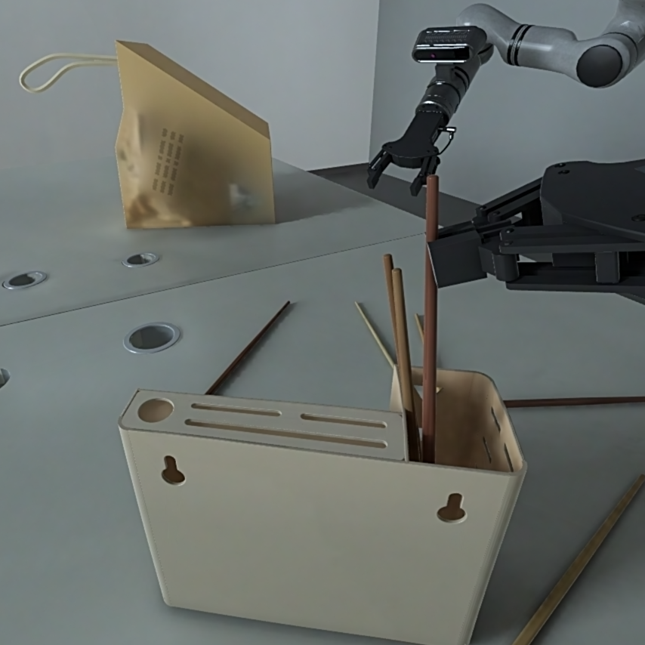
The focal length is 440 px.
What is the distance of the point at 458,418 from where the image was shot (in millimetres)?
301

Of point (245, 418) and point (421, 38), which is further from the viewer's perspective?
point (421, 38)

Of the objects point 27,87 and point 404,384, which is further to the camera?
point 27,87

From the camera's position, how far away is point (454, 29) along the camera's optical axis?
0.613m

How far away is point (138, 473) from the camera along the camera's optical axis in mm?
247

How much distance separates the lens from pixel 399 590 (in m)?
0.277

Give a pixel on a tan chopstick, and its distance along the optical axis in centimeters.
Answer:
(403, 337), 22.7 centimeters

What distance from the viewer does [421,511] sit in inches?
9.38

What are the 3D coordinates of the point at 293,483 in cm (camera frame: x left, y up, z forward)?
(1.6, -8.2, 23.8)

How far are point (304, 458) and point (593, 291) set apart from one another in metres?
0.145

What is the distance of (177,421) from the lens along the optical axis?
9.33 inches

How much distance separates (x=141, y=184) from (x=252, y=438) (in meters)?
0.821

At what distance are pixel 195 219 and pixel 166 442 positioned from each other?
2.609 feet

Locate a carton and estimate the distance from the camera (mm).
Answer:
(173, 139), 844 mm

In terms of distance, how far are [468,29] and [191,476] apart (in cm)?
66.8

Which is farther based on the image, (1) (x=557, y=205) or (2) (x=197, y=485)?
(2) (x=197, y=485)

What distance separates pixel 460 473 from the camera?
22.1 cm

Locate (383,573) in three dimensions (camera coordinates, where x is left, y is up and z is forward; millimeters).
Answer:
(-32, -140, 270)

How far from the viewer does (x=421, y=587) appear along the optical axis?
0.274 meters

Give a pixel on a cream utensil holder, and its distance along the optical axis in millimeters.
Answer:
(224, 505), 254 millimeters
